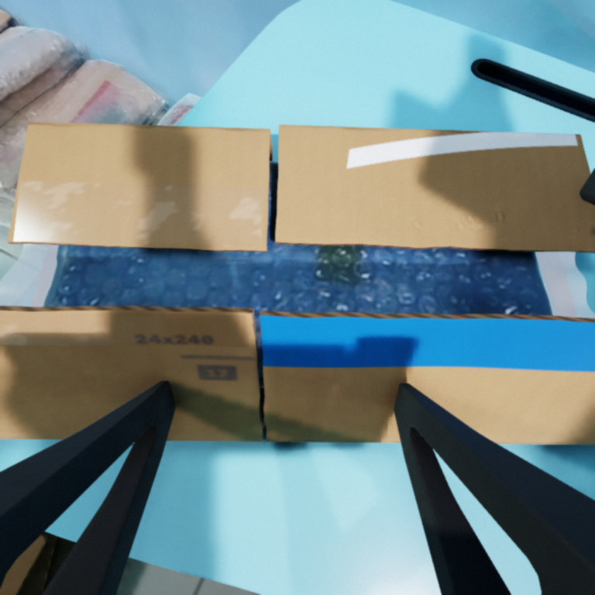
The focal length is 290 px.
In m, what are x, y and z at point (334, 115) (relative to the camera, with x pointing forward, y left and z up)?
(0.195, -0.025, 0.124)

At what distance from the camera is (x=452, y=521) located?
0.080 m

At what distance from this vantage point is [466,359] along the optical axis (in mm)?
99

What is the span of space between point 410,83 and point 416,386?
8.52 inches

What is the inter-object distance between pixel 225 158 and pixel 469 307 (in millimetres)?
143

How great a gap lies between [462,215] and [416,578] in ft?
0.540

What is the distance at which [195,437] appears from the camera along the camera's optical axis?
12.3 cm

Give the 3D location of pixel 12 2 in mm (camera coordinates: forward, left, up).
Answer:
(478, 478, 493)

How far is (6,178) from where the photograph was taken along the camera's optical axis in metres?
0.388

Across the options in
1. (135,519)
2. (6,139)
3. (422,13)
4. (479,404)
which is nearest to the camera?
(135,519)

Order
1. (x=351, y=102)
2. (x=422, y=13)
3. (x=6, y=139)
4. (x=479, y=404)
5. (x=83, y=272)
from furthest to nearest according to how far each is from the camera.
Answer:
(x=6, y=139), (x=422, y=13), (x=351, y=102), (x=83, y=272), (x=479, y=404)

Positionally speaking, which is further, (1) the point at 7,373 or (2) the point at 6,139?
(2) the point at 6,139

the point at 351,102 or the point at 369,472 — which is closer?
the point at 369,472

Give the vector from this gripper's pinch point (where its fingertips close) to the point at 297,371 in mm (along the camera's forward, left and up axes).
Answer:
(-7, -5, 10)

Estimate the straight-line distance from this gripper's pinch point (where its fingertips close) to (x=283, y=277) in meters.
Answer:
0.057

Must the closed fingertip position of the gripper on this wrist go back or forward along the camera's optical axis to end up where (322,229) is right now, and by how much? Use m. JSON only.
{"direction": "forward", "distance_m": 0.033}

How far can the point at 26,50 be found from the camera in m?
0.424

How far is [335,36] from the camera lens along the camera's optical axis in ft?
0.721

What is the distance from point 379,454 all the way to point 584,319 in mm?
95

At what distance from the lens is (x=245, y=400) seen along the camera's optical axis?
109mm

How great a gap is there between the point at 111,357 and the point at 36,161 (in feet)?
0.400

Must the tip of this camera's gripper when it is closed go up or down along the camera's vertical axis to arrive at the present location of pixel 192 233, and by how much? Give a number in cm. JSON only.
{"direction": "up", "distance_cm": 6.8}

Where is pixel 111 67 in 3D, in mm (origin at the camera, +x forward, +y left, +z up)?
(447, 292, 361)

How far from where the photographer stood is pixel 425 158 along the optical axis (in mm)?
148

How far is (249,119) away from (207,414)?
184 mm

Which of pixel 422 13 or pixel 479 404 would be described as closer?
pixel 479 404

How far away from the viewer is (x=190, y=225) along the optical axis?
0.142 m
